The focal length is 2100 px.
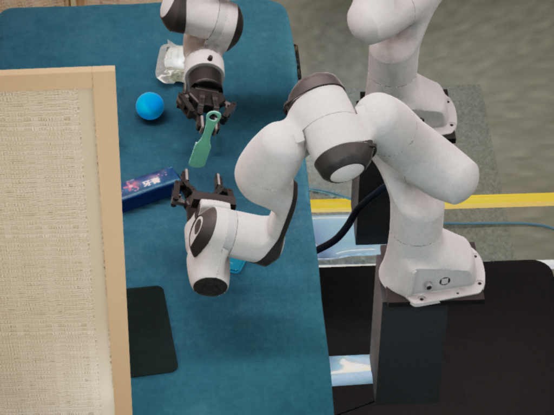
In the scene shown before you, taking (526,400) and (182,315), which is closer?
(182,315)

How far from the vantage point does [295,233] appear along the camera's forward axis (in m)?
4.540

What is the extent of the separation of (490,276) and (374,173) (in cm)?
55.2

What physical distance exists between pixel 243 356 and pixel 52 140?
3.093ft

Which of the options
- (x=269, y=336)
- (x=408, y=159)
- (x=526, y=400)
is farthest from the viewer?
(x=526, y=400)

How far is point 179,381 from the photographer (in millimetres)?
4234

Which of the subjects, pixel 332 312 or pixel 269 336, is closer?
pixel 269 336

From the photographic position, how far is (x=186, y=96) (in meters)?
4.522

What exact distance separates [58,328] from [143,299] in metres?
0.585

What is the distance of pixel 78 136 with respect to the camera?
3492 millimetres

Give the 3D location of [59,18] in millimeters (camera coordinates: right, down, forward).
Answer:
(-523, -455, 5056)

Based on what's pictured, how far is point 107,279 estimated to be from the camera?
371.9cm

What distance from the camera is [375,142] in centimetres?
396.4

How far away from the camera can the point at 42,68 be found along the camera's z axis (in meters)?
3.385

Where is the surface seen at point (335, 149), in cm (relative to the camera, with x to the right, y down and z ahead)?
(10.7, -10.6, 388.1)

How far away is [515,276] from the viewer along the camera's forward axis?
521.5 cm

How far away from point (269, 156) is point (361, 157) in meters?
0.173
